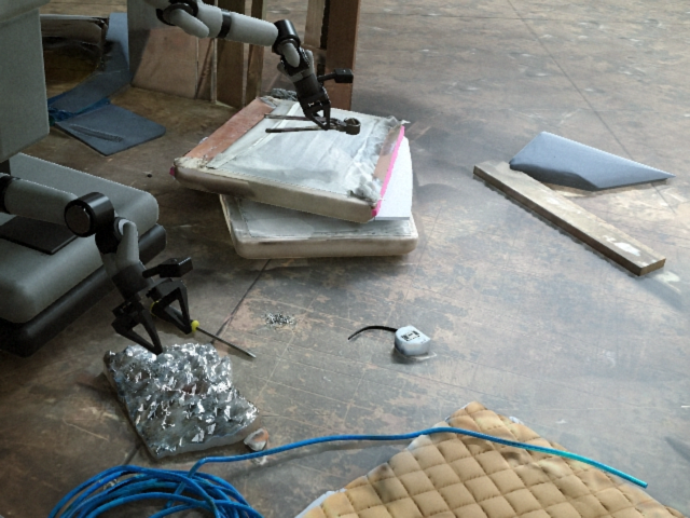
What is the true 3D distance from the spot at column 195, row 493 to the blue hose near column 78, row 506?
about 20 cm

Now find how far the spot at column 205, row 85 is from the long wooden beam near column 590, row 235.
about 127 cm

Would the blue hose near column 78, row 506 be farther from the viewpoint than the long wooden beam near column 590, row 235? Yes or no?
no

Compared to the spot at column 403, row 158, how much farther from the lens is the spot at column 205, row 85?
about 46 cm

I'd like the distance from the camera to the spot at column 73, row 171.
about 227 cm

